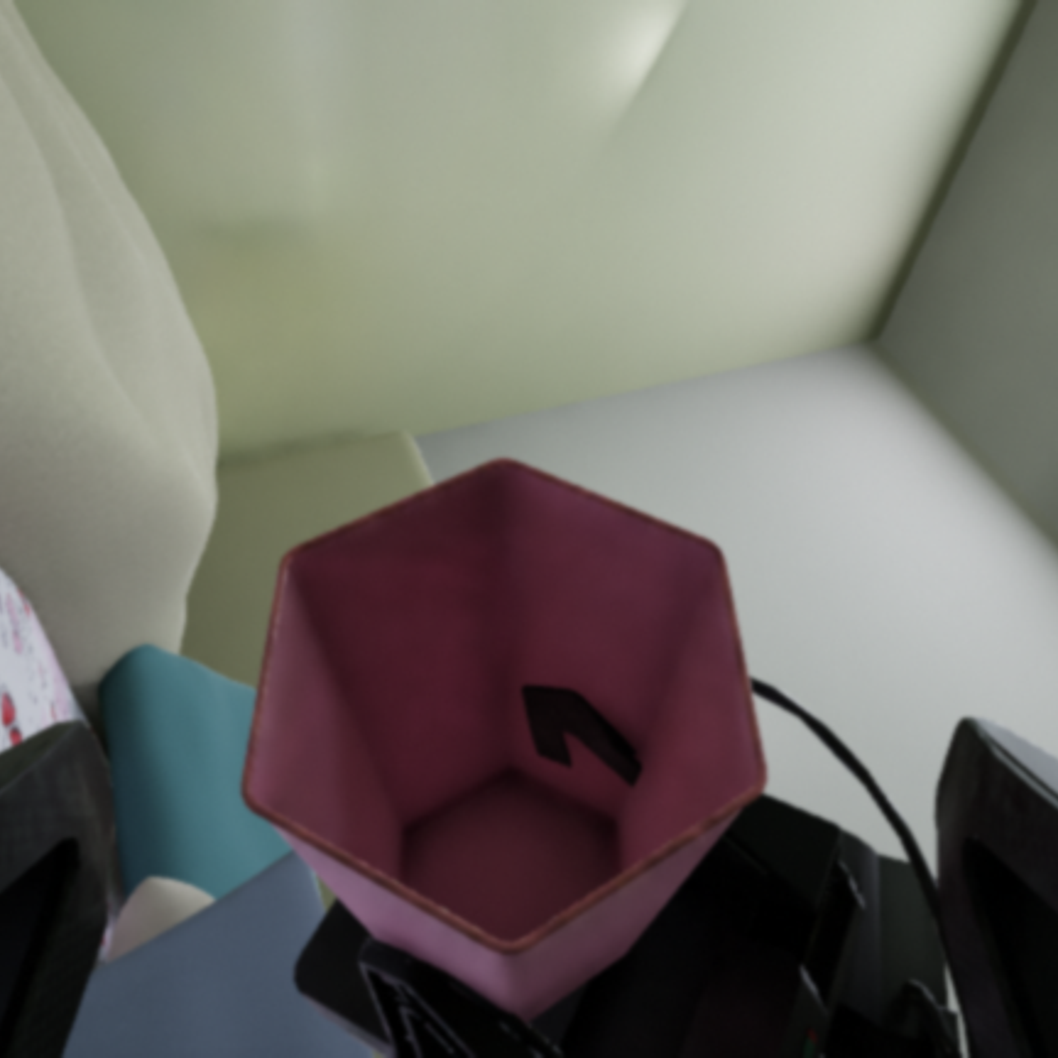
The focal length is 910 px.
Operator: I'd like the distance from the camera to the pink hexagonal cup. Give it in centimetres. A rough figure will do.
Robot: That's 17 cm.
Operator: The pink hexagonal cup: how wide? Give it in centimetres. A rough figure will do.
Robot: I'd say 7 cm.
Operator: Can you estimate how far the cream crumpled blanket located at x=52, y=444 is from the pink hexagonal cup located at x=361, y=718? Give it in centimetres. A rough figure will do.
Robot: Approximately 87 cm.
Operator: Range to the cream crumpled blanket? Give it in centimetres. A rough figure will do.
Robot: I'd say 90 cm.
